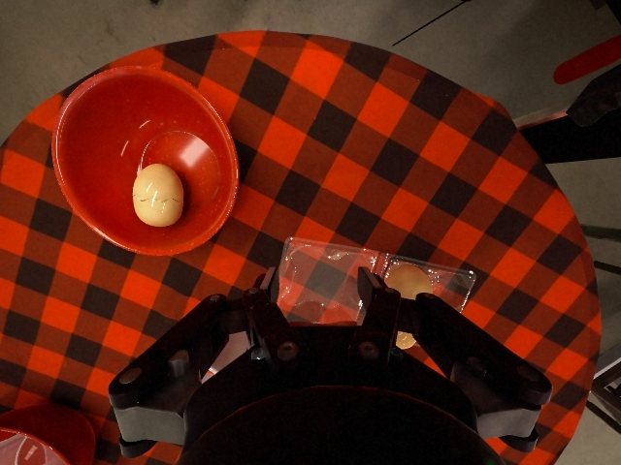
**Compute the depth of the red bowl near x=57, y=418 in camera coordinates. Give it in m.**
0.287 m

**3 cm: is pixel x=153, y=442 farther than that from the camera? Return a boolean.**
True

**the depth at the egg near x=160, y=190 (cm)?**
21.4 cm

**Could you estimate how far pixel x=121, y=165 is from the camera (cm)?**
23.8 cm

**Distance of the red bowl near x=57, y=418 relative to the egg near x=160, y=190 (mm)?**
347 mm

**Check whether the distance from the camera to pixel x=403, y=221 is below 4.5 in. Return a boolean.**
False

